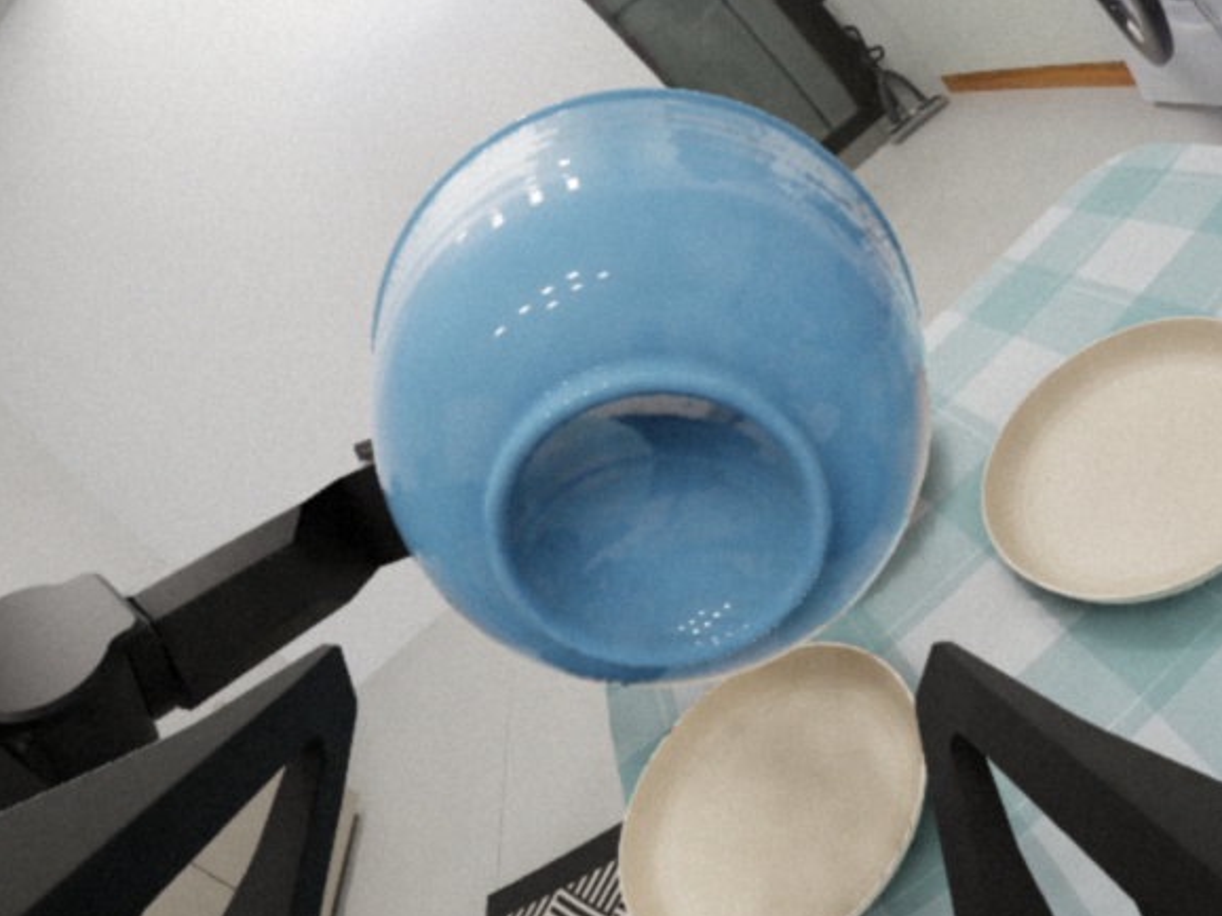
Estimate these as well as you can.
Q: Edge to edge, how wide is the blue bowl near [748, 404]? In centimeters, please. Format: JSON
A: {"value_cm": 12.2}
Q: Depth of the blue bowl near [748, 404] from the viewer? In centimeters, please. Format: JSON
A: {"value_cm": 12.8}
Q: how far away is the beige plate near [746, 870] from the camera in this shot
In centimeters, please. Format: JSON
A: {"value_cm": 35.7}
